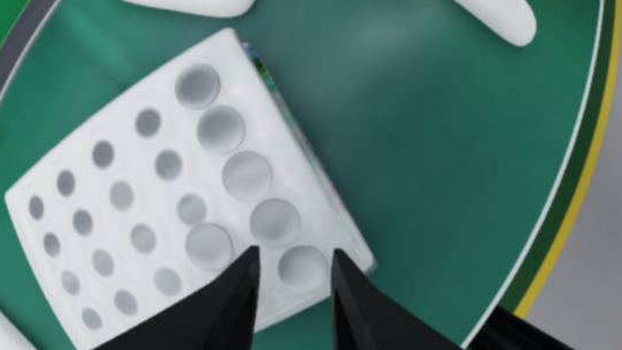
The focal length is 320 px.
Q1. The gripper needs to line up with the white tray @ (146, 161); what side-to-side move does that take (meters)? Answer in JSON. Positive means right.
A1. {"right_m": -0.064}

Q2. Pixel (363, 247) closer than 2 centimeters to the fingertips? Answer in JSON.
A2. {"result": false}

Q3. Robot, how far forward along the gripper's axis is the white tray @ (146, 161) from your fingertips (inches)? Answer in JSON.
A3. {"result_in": 0.9}

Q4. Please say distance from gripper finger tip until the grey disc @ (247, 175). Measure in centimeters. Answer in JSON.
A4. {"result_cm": 3.7}

